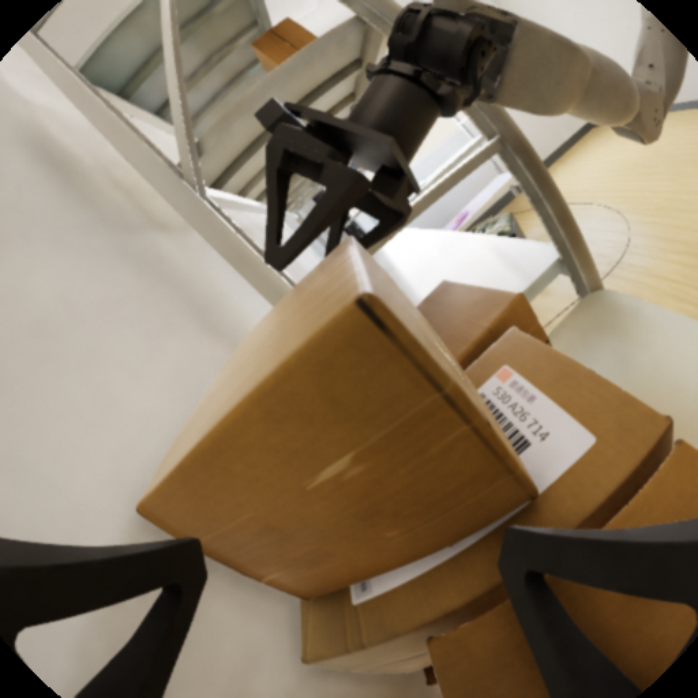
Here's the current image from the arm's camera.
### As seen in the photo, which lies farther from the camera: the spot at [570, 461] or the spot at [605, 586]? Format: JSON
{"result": "spot at [570, 461]"}

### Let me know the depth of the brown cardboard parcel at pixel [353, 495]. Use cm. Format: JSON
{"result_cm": 8.8}

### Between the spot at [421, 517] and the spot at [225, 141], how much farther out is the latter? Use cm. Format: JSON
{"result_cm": 28.5}

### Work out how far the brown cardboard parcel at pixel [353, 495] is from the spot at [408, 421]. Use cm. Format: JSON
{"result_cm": 3.2}

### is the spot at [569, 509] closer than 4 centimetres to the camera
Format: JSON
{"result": false}

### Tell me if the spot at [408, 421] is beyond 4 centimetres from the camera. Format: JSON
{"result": true}

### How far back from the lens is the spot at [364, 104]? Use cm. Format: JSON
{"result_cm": 16.3}

